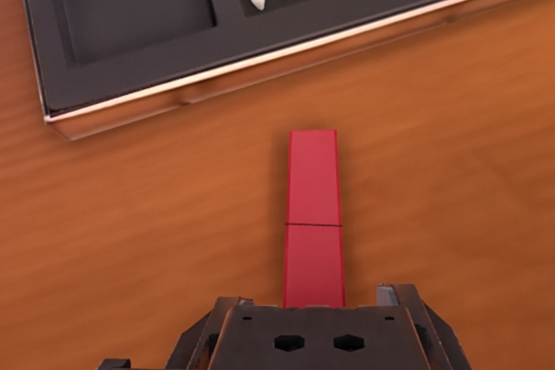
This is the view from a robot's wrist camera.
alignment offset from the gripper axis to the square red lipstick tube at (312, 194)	left by 0.1 centimetres; up by 3.2 centimetres
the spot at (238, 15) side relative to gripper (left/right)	left
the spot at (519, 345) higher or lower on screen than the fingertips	lower
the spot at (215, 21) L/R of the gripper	left
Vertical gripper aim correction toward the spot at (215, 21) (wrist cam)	up
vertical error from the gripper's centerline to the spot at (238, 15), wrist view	up by 9.7 centimetres
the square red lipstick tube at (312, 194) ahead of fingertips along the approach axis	0.9 centimetres
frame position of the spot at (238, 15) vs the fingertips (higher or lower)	higher
